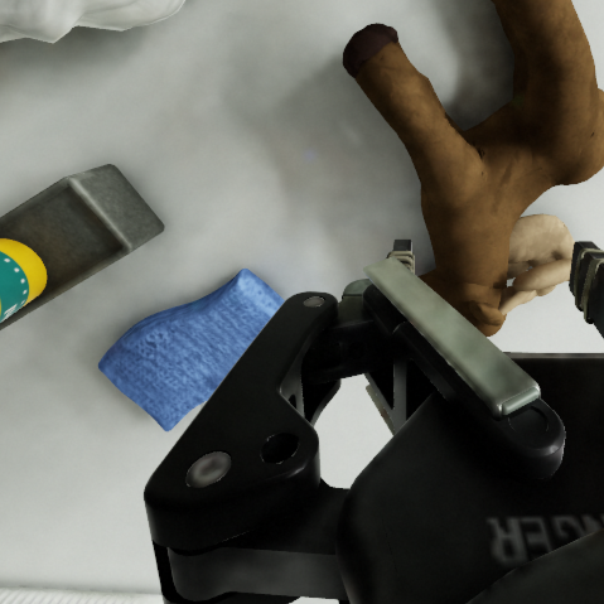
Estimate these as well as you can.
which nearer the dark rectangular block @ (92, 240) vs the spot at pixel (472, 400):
The spot at pixel (472, 400).
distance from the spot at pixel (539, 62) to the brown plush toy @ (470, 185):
0.061 m.
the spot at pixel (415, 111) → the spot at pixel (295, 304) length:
0.100 m.
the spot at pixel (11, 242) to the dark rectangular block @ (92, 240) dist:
0.037 m.
